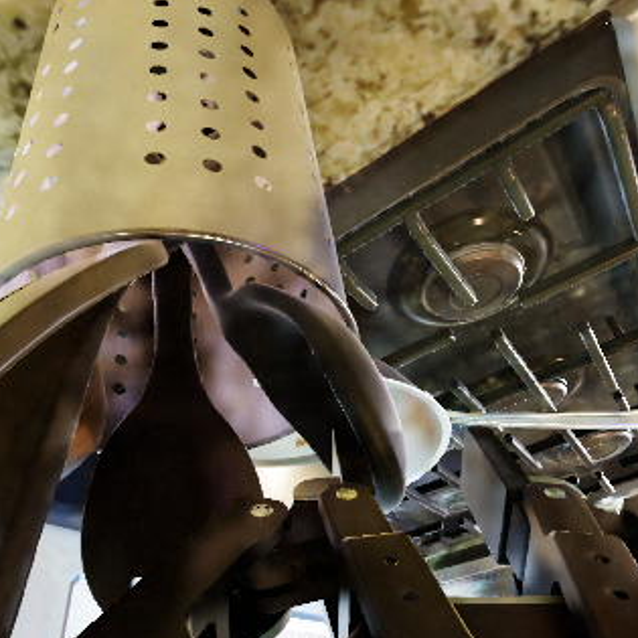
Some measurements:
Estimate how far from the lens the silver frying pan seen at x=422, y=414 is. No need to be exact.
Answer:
0.49 m.
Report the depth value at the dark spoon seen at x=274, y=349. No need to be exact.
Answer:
0.20 m.
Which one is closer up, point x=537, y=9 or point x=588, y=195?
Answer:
Point x=537, y=9.
